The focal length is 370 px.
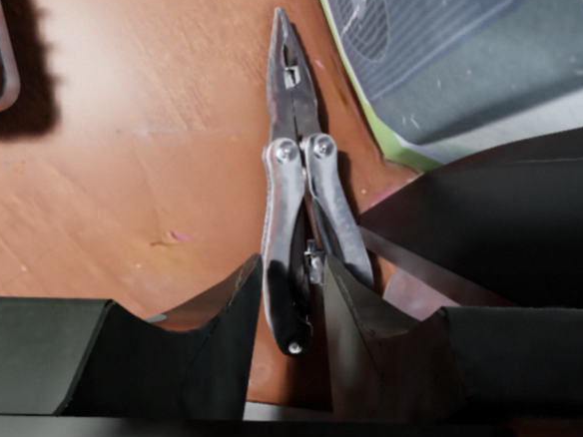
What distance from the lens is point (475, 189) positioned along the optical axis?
0.489 feet

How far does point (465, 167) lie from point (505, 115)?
70 mm

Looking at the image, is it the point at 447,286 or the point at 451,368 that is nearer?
the point at 451,368

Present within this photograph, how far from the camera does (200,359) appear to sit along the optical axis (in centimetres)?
7.0

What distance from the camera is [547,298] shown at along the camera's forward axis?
8.0cm

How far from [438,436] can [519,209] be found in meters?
0.11

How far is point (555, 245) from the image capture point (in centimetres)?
9.4

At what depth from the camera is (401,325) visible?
7.5 cm

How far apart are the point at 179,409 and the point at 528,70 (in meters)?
0.10

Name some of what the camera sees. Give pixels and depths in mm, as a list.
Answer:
- silver folding multitool pliers [311, 164]: 164 mm

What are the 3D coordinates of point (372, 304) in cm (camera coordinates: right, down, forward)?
(2.0, 2.2, 9.2)

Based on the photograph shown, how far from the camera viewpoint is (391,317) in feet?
0.27

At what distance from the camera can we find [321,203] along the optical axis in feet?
0.55

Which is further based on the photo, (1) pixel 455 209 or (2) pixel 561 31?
(1) pixel 455 209

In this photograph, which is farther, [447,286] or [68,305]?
[447,286]

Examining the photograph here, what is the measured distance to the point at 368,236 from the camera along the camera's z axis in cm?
17.7

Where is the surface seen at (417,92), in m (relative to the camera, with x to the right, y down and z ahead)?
(0.045, -0.044, 0.133)
